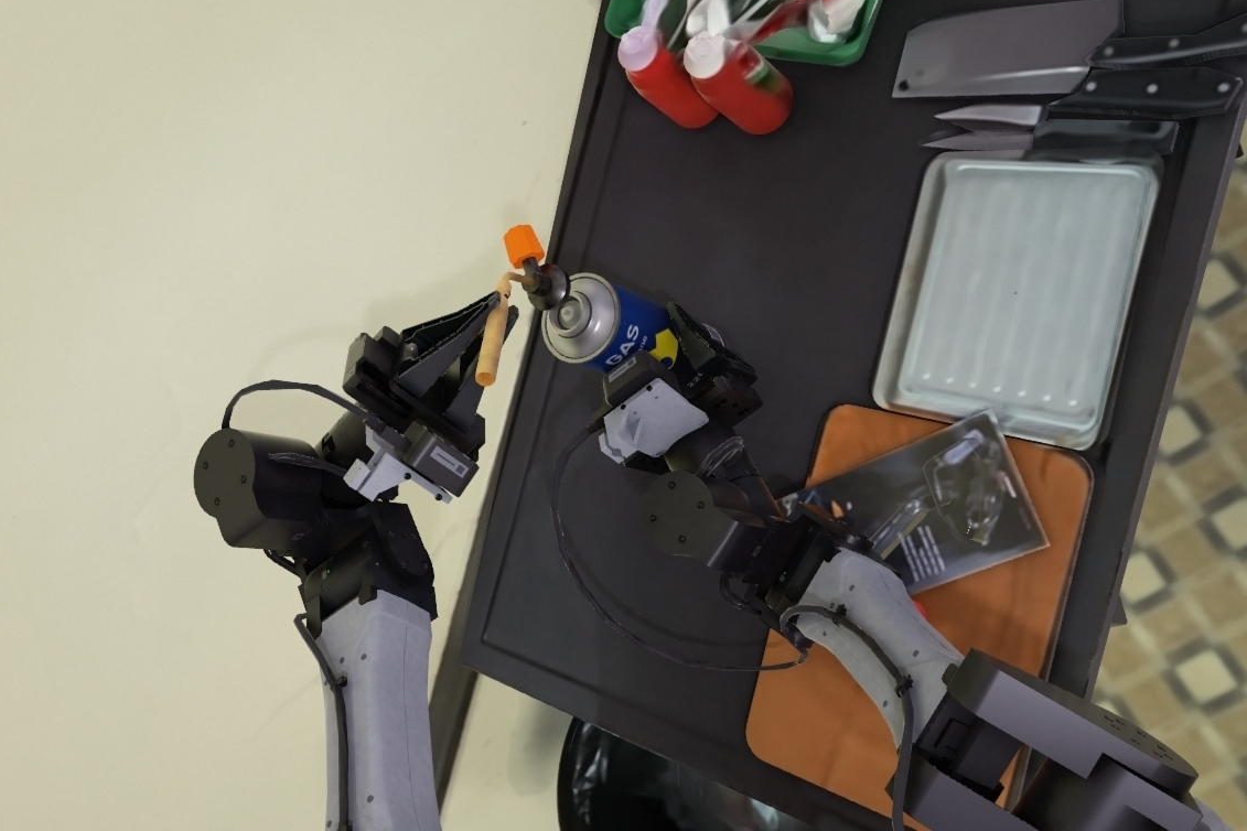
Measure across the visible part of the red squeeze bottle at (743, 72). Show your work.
True span ≈ 5.4 cm
Edge pixels: (715, 108), (759, 53)
Apparent span = √((759 - 715)² + (108 - 53)²) = 70 px
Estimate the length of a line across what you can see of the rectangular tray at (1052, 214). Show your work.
True span ≈ 16.7 cm
Edge pixels: (904, 254), (1135, 303)
Apparent span = √((1135 - 904)² + (303 - 254)²) = 236 px
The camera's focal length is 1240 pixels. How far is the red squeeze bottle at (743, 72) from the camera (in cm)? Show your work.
Distance = focal length × true span / apparent span = 1240 × 5.4 / 70 = 95.7 cm
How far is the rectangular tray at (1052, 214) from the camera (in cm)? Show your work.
Distance = focal length × true span / apparent span = 1240 × 16.7 / 236 = 87.7 cm
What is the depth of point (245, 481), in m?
0.759
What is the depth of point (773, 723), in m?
0.951
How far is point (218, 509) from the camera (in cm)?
76.9
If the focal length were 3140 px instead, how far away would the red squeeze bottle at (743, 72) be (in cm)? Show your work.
Distance = focal length × true span / apparent span = 3140 × 5.4 / 70 = 242.2 cm
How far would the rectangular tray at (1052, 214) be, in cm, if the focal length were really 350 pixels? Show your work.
Distance = focal length × true span / apparent span = 350 × 16.7 / 236 = 24.8 cm
